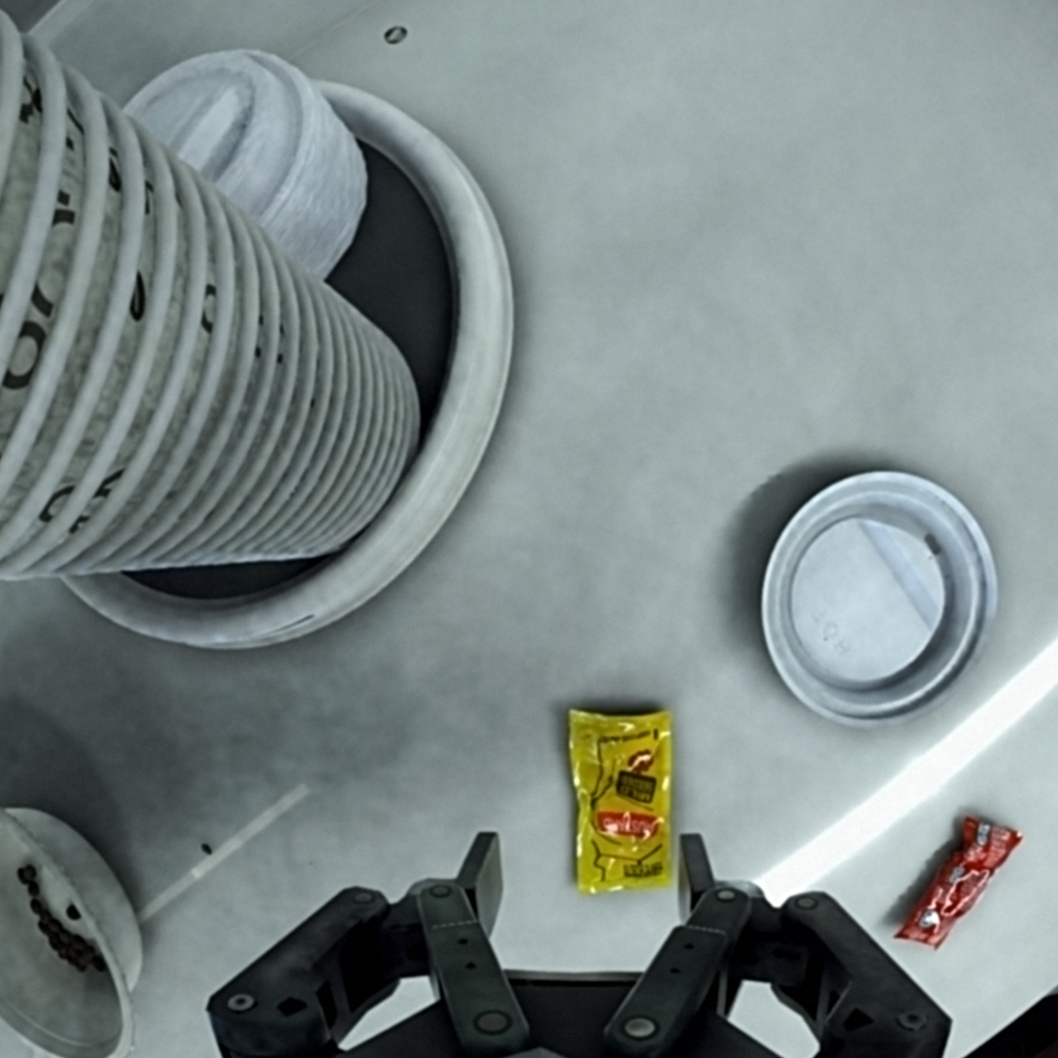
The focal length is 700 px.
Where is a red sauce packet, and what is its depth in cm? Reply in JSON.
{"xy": [965, 871], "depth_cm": 26.4}
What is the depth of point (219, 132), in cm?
15.4
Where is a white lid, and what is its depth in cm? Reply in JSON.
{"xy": [881, 643], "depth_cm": 25.6}
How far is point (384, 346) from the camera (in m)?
0.199
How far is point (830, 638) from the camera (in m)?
0.256
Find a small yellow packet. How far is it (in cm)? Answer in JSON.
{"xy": [625, 814], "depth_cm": 25.6}
